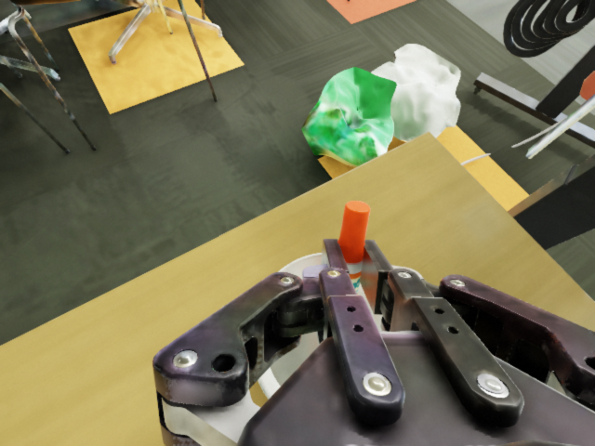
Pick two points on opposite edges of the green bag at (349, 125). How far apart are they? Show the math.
Actual size: about 33.9 cm
Endpoints: (337, 159), (369, 72)
Size in the image = sqrt((369 - 337)^2 + (159 - 72)^2) = 93 px
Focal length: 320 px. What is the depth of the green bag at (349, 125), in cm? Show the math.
Depth = focal length * actual size / size in the image = 320 * 33.9 / 93 = 116.6 cm
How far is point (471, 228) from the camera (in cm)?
30.8
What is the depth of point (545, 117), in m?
1.309
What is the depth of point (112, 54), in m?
1.386
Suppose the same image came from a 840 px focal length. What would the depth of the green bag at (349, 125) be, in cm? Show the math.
Depth = focal length * actual size / size in the image = 840 * 33.9 / 93 = 306.2 cm
